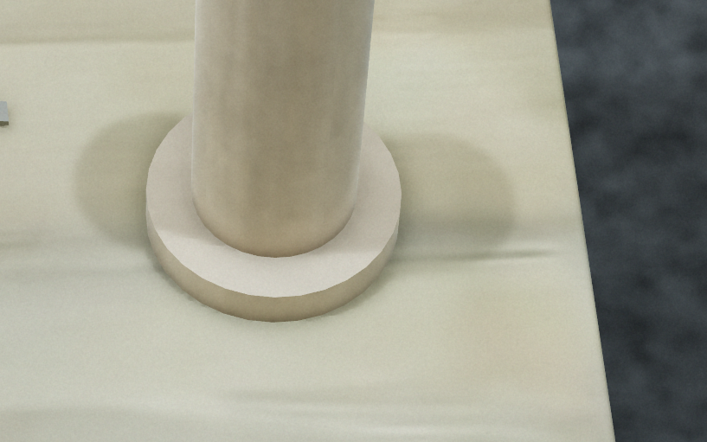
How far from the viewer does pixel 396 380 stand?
3.465ft

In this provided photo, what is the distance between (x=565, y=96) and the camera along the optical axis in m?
2.193

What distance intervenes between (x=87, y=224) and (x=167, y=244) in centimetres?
3.3

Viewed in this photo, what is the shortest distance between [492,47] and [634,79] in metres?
1.080

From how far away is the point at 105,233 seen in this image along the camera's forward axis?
1082 mm

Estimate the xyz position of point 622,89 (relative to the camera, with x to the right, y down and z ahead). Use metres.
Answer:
(0.172, -0.084, 2.199)

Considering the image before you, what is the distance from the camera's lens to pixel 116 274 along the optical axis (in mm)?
1073

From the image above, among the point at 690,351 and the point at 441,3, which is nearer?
the point at 441,3

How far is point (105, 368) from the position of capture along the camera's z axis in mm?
1053

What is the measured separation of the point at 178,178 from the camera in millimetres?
1077

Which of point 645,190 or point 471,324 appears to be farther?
point 645,190

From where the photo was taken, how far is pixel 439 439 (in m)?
1.045

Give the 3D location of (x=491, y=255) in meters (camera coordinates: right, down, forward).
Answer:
(0.044, 0.011, 1.085)

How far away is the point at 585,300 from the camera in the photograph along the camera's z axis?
1.077 meters

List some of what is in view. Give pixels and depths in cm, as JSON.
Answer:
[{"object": "wooden stand", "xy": [293, 58], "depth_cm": 98.0}]

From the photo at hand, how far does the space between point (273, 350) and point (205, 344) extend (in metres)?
0.021

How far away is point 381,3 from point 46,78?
4.51 inches
